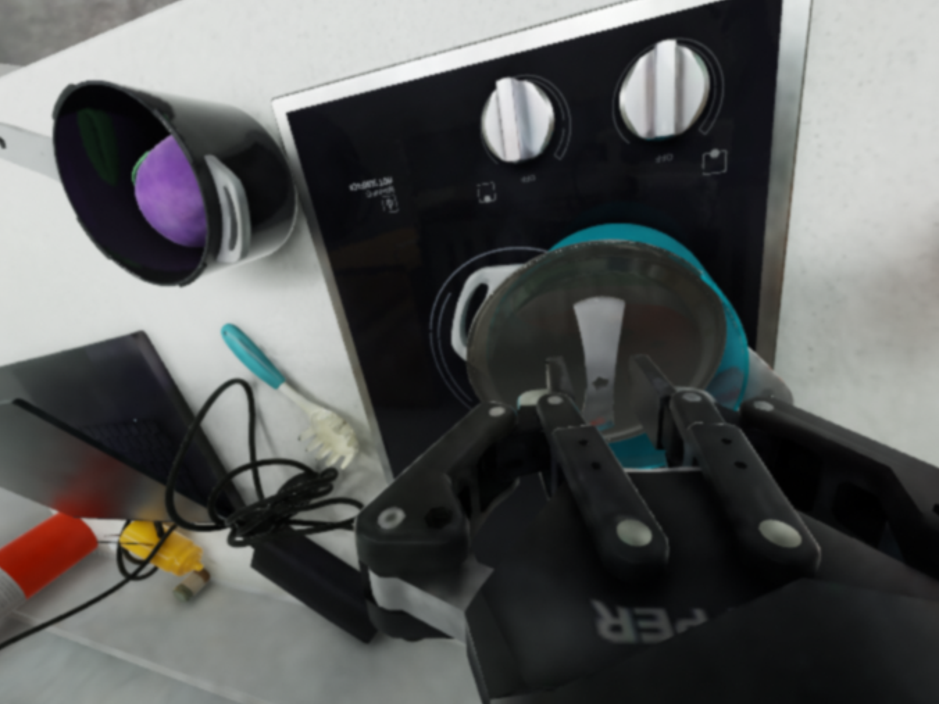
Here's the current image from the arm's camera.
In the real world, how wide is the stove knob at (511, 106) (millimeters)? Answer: 41 mm
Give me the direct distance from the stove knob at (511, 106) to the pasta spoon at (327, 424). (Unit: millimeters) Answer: 311 mm
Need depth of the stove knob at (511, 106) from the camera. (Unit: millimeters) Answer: 208 mm
